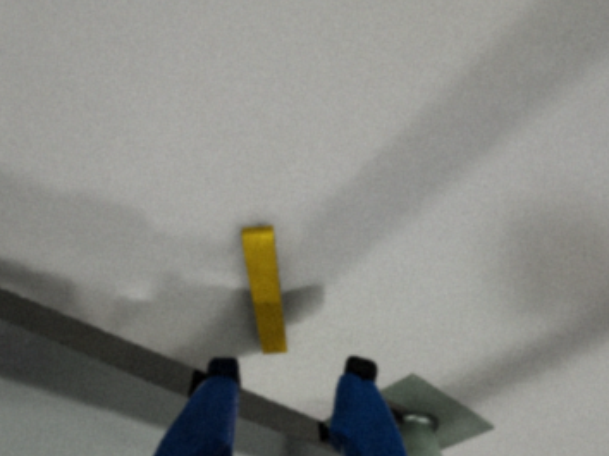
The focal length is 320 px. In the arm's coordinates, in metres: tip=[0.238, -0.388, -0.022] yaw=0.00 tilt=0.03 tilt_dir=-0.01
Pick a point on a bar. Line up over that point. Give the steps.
Bar: at (260, 267)
Going straight down, the gripper lands at: (282, 279)
Error right in the picture ≈ -0.009 m
Error up in the picture ≈ 0.016 m
Picture right, in the arm's axes = (cos(yaw), sin(yaw)) = (cos(0.00), sin(0.00)) = (1.000, 0.000)
Picture up, in the arm's axes = (-sin(yaw), cos(yaw)) = (0.000, 1.000)
Move = error right × picture right + error up × picture up = -0.009 × (1.000, 0.000) + 0.016 × (0.000, 1.000) = (-0.009, 0.016) m
Goal = tip + move = (0.238, -0.388) + (-0.009, 0.016) = (0.229, -0.372) m
Distance to move = √((-0.009)² + 0.016²) = 0.018 m
Lined up before the move (within 0.02 m)? 0.018 < 0.02, so yes
